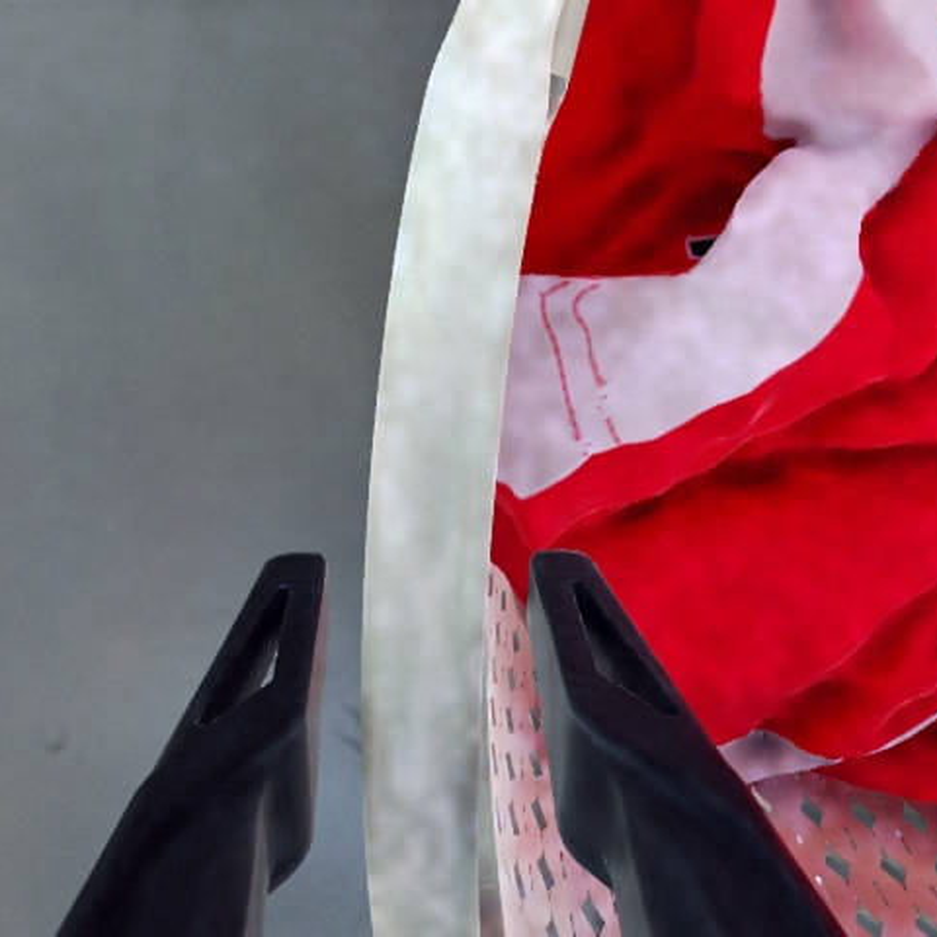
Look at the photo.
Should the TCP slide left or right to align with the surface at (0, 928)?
Left!
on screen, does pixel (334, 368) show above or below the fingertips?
Pixel (334, 368) appears above the fingertips in the image.
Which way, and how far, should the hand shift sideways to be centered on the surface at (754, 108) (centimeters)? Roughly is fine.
5 cm to the right or so.
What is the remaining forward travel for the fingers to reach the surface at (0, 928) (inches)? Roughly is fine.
Roughly 4 in.
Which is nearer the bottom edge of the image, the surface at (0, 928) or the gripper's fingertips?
The surface at (0, 928) is closer to the bottom edge than the gripper's fingertips.
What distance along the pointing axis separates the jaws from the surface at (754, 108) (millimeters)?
Roughly 83 mm ahead of the tips.
